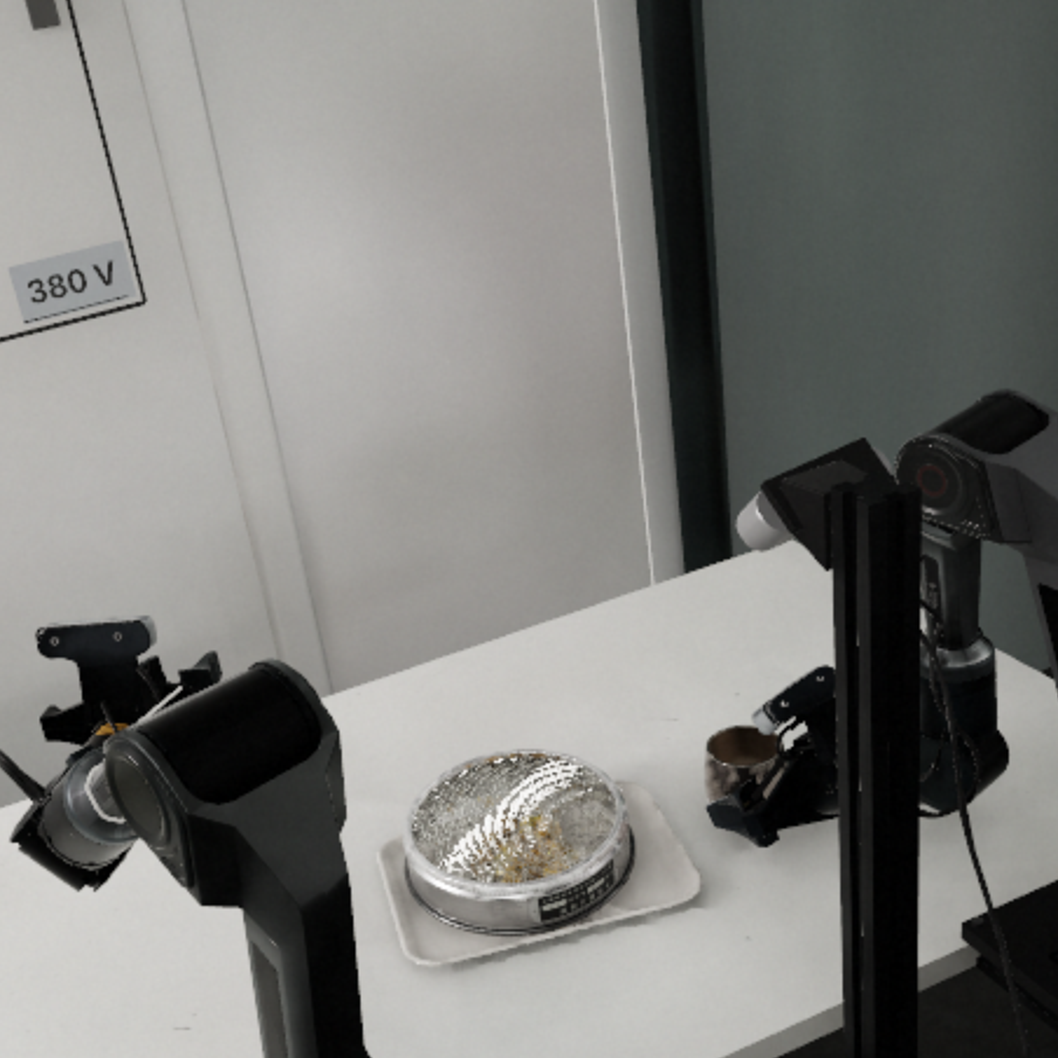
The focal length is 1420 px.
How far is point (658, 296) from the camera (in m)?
2.105
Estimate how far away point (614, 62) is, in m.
1.937
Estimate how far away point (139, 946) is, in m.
1.257
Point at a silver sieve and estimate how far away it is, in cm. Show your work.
Location: (509, 916)
Endpoints: (403, 842), (636, 842)
Apparent size = 636 - 403 = 233 px
Actual size ≈ 20.7 cm
Depth = focal length × actual size / apparent size = 1420 × 20.7 / 233 = 126.2 cm
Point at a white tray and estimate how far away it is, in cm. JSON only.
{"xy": [424, 942], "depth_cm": 120.0}
